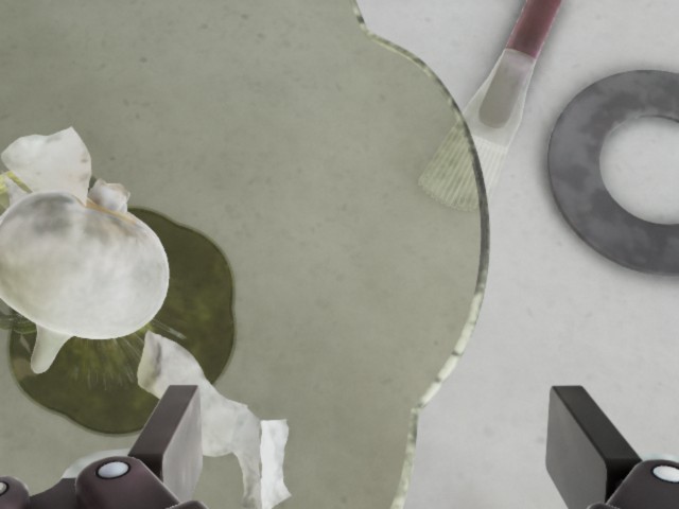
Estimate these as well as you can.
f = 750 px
The white garlic bulb at (58, 230) sits eight inches from the camera.
The garlic skin at (175, 361) sits nine inches from the camera.
The point at (544, 110) sits sixteen inches from the camera.
The point at (621, 372) sits fourteen inches from the camera.
The point at (592, 262) sits fifteen inches from the camera.
